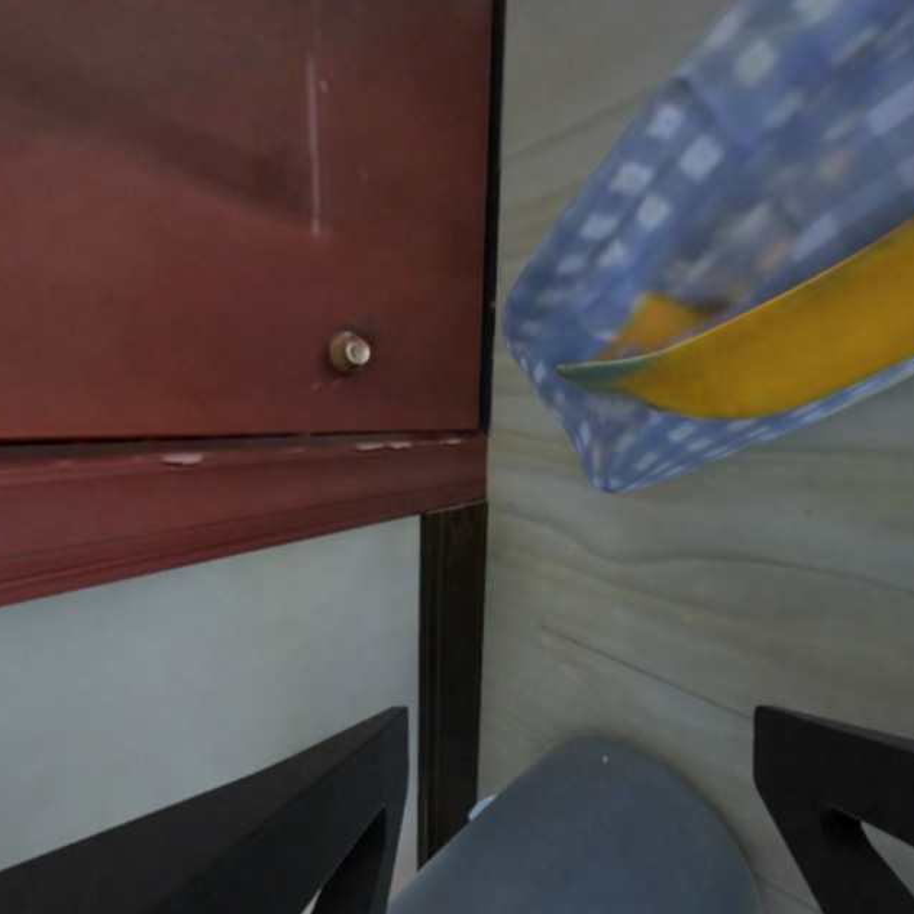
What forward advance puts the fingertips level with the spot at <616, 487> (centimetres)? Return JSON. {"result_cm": 13.0}
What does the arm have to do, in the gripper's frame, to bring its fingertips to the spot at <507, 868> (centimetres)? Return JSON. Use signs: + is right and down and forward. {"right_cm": -0.7, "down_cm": 21.8, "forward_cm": 19.2}
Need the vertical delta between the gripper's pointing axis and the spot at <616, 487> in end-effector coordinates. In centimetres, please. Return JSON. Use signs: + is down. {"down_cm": -3.7}
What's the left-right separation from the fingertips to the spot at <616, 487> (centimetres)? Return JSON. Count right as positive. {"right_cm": 4.4}
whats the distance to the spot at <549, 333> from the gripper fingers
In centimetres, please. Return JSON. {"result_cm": 17.6}
